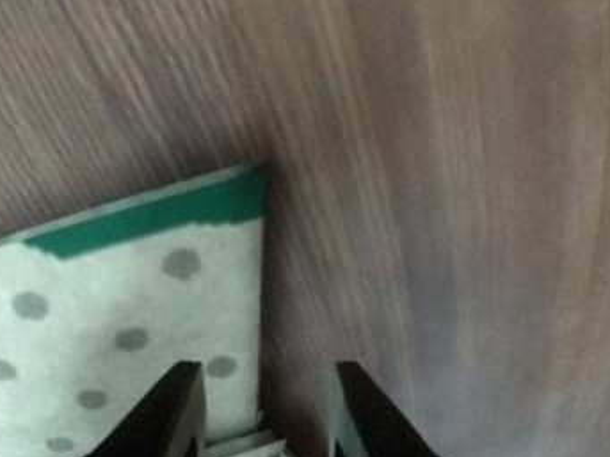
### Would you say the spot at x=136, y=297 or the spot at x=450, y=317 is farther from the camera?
the spot at x=450, y=317

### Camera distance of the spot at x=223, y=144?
11.5 cm

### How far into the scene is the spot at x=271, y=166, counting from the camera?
12.1 cm

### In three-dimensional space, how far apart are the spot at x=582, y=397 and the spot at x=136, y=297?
20.7 cm

